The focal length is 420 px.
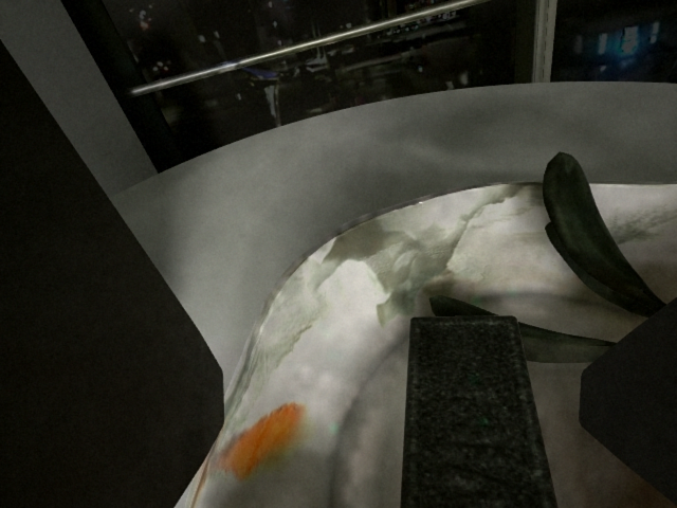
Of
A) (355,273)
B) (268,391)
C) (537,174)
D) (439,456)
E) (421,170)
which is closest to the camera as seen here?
(439,456)

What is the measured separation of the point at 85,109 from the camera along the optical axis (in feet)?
3.96

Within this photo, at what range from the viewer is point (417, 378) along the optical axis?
173 millimetres

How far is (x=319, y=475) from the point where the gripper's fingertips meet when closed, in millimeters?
127

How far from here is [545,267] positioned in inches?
9.59

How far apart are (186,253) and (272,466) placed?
24.3 cm

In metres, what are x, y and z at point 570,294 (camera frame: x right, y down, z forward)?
(0.133, 0.023, 0.244)

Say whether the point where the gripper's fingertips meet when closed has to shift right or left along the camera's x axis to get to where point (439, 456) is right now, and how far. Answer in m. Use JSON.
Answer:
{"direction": "right", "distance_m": 0.022}

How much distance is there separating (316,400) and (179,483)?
14.9 centimetres

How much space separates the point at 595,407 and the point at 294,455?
14.0cm

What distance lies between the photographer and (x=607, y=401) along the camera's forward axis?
0.08 metres

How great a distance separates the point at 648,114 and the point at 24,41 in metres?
1.28

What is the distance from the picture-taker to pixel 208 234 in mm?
394

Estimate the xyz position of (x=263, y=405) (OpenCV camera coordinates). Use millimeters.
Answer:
(-31, 63, 178)

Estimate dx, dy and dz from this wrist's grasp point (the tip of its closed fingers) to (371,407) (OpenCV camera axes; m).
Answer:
(0.004, 0.051, 0.133)

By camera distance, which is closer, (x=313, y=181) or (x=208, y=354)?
(x=208, y=354)

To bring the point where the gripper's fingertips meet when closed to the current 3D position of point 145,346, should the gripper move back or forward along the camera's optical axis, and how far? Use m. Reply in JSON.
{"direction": "back", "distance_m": 0.034}

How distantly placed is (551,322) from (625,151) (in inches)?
7.79

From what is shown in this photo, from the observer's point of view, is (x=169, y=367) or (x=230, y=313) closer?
(x=169, y=367)

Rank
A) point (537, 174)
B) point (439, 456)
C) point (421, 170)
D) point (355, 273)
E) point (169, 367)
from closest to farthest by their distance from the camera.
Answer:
point (169, 367)
point (439, 456)
point (355, 273)
point (537, 174)
point (421, 170)

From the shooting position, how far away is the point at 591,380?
8.5cm

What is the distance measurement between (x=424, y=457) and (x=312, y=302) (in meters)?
0.08

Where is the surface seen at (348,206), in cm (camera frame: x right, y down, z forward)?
(0.9, -4.2, 37.5)

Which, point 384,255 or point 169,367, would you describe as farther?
point 384,255

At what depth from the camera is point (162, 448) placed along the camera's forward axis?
60mm

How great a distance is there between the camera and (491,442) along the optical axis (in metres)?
0.15

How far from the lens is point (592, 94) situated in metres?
0.43
